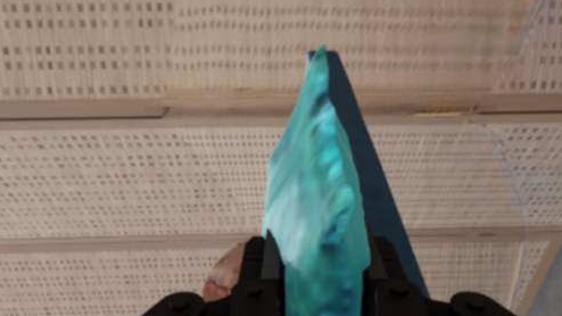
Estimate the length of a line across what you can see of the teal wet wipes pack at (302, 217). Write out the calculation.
True size ≈ 3.4 cm
Edge pixels: (263, 224), (362, 209)
Size in the image = √((362 - 263)² + (224 - 209)²) = 100 px
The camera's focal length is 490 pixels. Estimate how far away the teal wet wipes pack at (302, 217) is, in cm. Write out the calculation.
Distance = focal length × true size / size in the image = 490 × 3.4 / 100 = 16.7 cm
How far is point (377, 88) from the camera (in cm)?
79.0
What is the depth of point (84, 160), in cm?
89.3
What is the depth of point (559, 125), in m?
0.845
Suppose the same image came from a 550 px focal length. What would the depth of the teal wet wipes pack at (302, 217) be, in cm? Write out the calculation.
Distance = focal length × true size / size in the image = 550 × 3.4 / 100 = 18.7 cm
